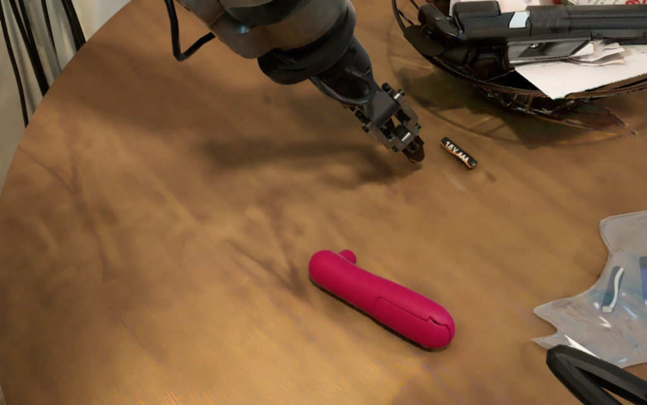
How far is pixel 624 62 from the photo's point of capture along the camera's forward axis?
0.640 meters

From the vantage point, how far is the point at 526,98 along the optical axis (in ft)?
2.467

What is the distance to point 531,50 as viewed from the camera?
2.080ft

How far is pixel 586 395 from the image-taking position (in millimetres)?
191

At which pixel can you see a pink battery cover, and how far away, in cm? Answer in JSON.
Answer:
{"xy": [434, 331], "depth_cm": 54.0}

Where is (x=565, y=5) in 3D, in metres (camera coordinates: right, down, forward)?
(0.224, -0.182, 0.671)

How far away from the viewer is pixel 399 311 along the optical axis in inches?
21.70

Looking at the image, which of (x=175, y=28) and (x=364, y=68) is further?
(x=364, y=68)

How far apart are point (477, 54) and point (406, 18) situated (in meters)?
0.089

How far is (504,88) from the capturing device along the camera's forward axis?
2.036 ft

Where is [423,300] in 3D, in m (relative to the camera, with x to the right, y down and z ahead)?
(0.076, 0.075, 0.550)

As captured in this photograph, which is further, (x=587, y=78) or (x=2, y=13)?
(x=2, y=13)

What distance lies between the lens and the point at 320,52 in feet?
1.693

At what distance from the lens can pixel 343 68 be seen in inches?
21.27

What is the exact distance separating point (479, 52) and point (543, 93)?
9.1 centimetres

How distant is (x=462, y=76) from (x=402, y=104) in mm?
87

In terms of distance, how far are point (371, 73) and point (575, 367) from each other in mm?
403

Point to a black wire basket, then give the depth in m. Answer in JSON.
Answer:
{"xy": [586, 95], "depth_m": 0.608}

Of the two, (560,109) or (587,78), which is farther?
(560,109)
